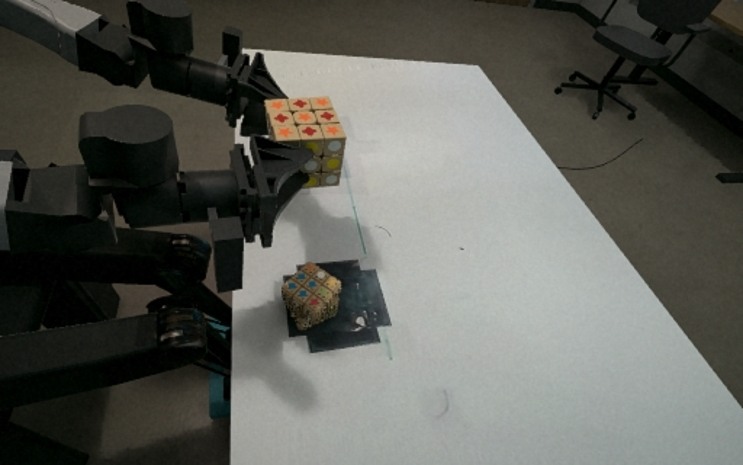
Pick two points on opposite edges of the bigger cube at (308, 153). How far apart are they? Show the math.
Physical span ≈ 12.3 cm
Endpoints: (302, 97), (312, 187)
Apparent span = √((312 - 302)² + (187 - 97)²) = 91 px
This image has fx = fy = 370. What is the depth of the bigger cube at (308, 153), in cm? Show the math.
Depth = focal length × physical span / apparent span = 370 × 12.3 / 91 = 50.0 cm
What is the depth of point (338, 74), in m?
1.018
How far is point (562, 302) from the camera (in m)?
0.647
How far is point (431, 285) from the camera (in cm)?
62.2
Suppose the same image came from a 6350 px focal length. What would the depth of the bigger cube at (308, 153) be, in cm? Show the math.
Depth = focal length × physical span / apparent span = 6350 × 12.3 / 91 = 858.3 cm
